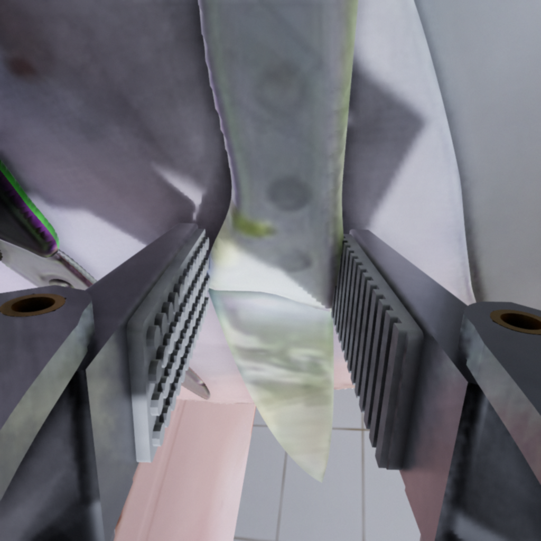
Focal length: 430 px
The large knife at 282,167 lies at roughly 0.077 m from the camera.
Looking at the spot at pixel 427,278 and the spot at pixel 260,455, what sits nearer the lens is the spot at pixel 427,278.
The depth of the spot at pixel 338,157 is 0.078 m.
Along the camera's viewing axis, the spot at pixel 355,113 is 0.090 m out.
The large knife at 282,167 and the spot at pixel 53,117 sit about 0.057 m from each other.
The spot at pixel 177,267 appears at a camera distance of 0.075 m.
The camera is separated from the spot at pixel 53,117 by 0.097 m.
